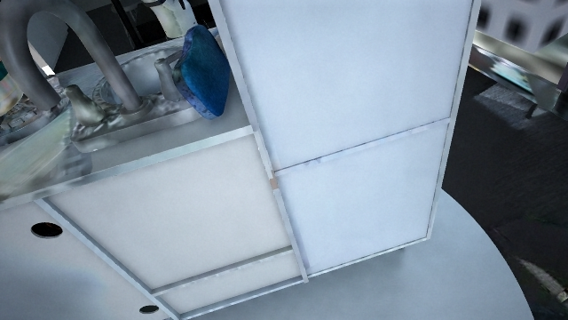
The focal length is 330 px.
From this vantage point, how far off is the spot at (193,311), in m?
0.605
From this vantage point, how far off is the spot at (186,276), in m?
0.527
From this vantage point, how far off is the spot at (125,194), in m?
0.382
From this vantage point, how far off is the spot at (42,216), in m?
0.375
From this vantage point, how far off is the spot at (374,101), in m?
0.378
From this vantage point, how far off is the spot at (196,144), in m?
0.346
